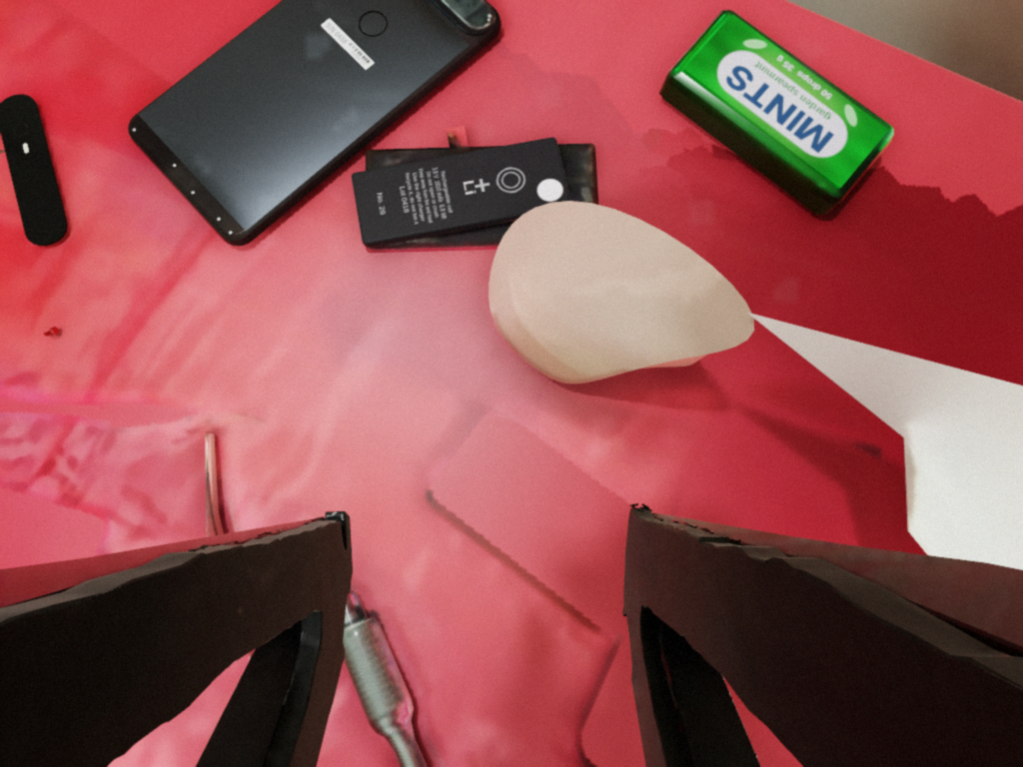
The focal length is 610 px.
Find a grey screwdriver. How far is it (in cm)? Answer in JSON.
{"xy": [363, 656], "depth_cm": 22.0}
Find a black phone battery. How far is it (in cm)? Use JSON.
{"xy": [534, 169], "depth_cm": 25.9}
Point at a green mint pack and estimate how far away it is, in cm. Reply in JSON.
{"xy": [816, 127], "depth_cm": 25.0}
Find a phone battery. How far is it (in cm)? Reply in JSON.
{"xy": [456, 243], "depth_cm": 25.9}
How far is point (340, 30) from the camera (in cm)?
26.8
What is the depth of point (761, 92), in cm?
25.3
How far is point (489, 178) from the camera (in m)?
0.258
